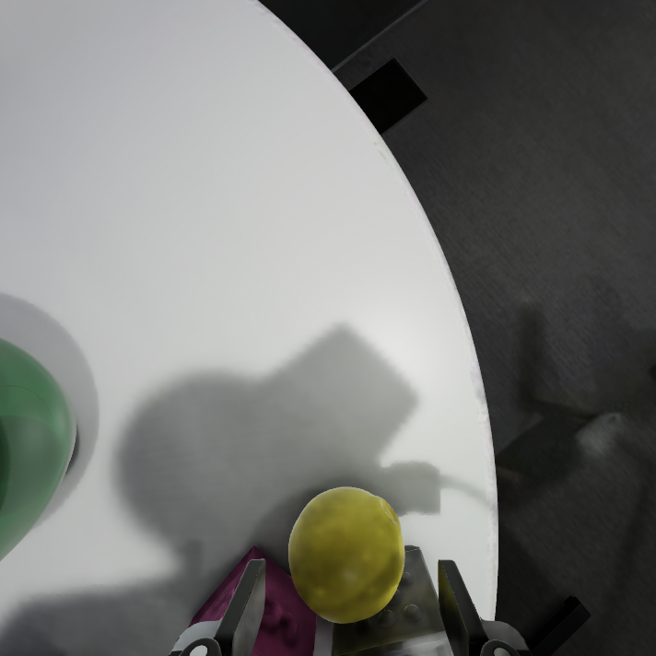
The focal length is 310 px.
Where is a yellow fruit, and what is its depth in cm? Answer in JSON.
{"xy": [349, 561], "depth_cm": 14.0}
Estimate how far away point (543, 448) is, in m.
1.237
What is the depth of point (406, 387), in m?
0.200
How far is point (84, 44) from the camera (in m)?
0.213
